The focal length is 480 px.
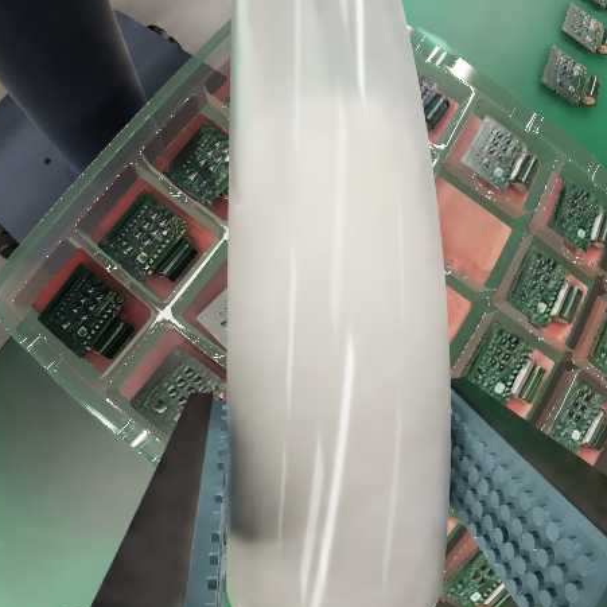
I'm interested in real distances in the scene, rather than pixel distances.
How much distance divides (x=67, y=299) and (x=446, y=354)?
0.913 ft

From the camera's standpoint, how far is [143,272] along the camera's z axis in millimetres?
305

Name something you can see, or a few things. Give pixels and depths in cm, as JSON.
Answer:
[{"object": "white squeeze bottle", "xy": [353, 529], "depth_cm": 7.4}]

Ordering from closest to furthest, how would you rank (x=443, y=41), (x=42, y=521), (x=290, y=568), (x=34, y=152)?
(x=290, y=568), (x=42, y=521), (x=443, y=41), (x=34, y=152)

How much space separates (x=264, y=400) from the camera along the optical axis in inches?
3.14

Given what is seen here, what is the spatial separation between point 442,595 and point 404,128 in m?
0.348

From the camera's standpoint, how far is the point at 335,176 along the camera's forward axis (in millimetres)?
78

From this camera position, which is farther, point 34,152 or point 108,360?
point 34,152

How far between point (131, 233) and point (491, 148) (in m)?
0.275

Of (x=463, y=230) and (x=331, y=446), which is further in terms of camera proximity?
(x=463, y=230)

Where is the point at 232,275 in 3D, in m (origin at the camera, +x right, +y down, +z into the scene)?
(-0.013, -0.005, 0.090)

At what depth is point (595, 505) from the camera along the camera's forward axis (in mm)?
55

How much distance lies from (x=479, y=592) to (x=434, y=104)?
1.217 feet

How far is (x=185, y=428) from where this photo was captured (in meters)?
0.082

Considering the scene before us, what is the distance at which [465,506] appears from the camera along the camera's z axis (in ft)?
0.288

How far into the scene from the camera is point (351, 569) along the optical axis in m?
0.073

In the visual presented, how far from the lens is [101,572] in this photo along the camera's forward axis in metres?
0.293

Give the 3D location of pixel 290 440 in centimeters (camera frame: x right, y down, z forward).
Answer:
(-0.2, 2.2, 7.7)
